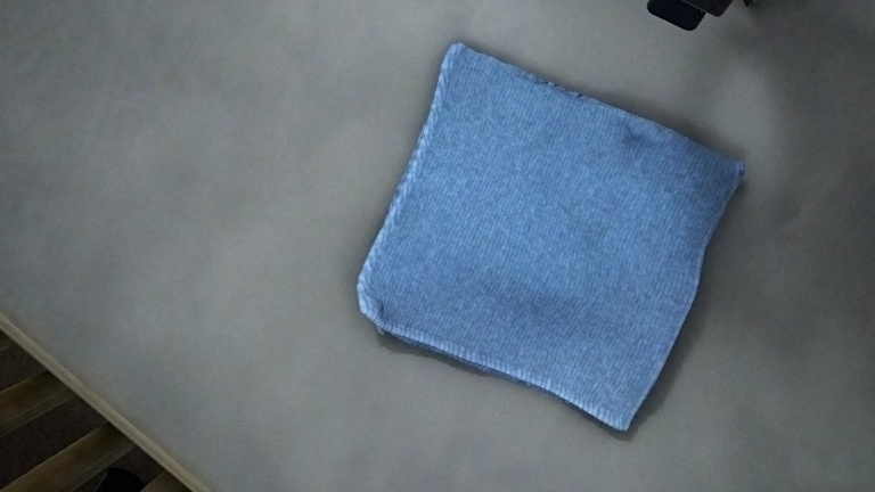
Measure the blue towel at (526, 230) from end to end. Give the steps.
Physical span ≈ 15.1 cm
Edges: (400, 180), (693, 298)
Apparent span = sqrt((693 - 400)^2 + (298 - 180)^2) = 316 px
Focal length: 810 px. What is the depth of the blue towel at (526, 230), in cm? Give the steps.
Distance from the camera = focal length * physical span / apparent span = 810 * 15.1 / 316 = 38.7 cm
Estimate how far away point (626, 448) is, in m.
0.404
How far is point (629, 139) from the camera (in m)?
0.396
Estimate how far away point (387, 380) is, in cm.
41.7
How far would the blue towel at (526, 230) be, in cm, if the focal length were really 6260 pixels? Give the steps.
Distance from the camera = focal length * physical span / apparent span = 6260 * 15.1 / 316 = 299.1 cm
